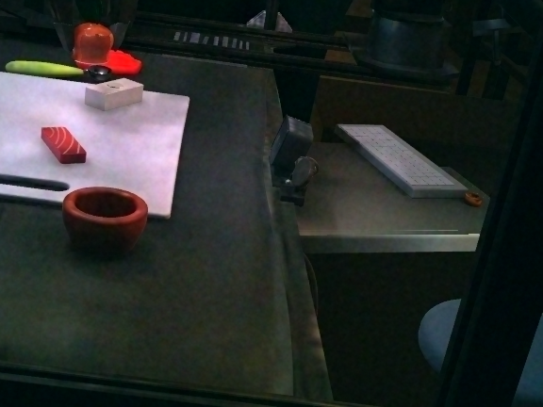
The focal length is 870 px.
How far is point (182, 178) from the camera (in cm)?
86.4
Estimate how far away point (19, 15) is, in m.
1.248
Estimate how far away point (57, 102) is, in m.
1.012
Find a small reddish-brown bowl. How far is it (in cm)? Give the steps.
Location: (109, 222)
Edges: (63, 221), (146, 221)
Apparent size = 146 - 63 = 83 px
True size ~ 6.6 cm
Distance from the camera = focal length * true size / apparent size = 870 * 6.6 / 83 = 69.2 cm
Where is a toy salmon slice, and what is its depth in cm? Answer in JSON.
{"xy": [61, 136], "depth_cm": 87.8}
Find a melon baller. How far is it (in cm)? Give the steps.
Location: (35, 68)
Edges: (5, 66), (111, 74)
Apparent size = sqrt((111 - 5)**2 + (74 - 66)**2) = 106 px
True size ~ 13.4 cm
Distance from the camera = focal length * true size / apparent size = 870 * 13.4 / 106 = 110.0 cm
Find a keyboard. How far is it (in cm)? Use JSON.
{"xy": [424, 181], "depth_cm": 159.9}
